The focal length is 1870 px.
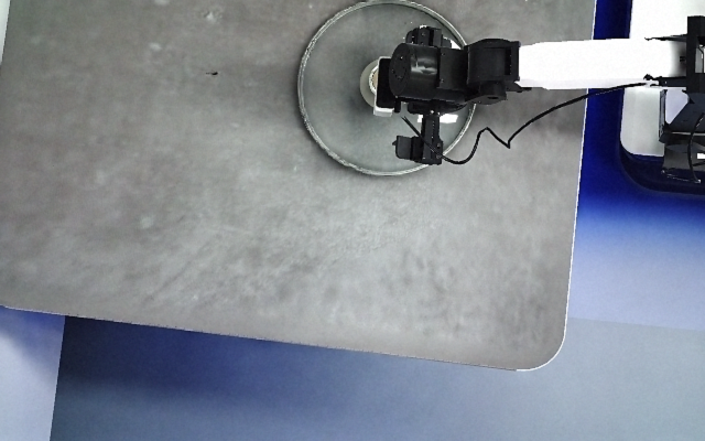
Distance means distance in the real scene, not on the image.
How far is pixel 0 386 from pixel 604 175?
3.648 ft

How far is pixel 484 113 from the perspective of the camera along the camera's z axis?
245.1cm

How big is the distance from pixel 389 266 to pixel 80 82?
47.3 cm

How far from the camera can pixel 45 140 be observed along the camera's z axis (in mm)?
2452

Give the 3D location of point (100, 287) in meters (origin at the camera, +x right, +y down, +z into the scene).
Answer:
(-0.327, 0.087, 2.427)

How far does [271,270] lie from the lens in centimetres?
242.8

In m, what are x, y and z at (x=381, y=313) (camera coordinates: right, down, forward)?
(0.038, 0.121, 2.420)

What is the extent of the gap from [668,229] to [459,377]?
43.6 centimetres

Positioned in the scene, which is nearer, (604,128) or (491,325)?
(491,325)

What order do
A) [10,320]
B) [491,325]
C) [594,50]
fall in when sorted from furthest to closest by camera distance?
1. [10,320]
2. [491,325]
3. [594,50]

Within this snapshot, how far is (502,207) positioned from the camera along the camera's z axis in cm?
243.5

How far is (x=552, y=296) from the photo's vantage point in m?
2.420

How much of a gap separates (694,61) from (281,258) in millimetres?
668

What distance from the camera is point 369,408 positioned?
3155 millimetres

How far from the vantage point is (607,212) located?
10.471 ft

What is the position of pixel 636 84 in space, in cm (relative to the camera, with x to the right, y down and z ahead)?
(31.2, -15.0, 205.3)

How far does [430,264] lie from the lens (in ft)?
7.963

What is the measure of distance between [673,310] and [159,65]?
1.126 meters

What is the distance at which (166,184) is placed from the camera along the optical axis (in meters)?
2.443

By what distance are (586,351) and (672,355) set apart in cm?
14.5

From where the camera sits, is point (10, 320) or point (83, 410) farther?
point (83, 410)

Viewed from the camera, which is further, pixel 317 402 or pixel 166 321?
pixel 317 402

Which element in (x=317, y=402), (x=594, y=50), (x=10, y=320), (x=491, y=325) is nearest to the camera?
(x=594, y=50)
